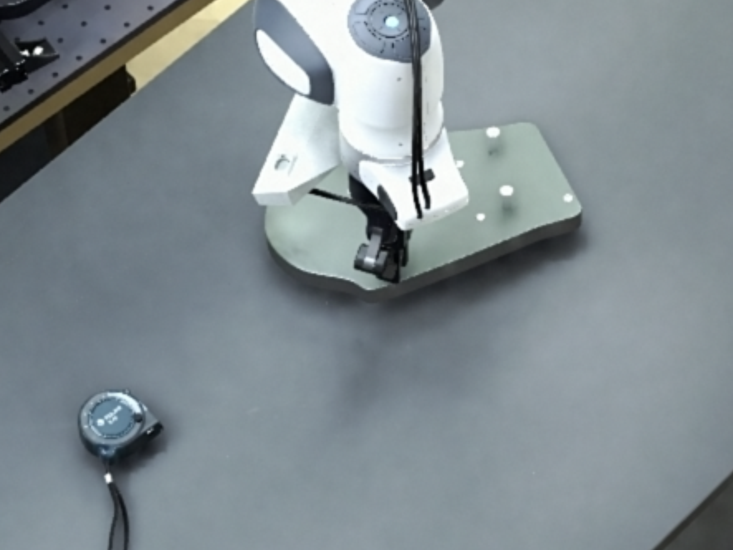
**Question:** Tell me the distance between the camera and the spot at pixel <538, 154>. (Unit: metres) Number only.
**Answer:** 2.95

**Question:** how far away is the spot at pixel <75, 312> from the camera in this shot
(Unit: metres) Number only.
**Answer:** 2.90

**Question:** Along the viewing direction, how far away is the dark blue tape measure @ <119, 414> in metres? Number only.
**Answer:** 2.80

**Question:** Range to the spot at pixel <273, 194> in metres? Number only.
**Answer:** 2.69

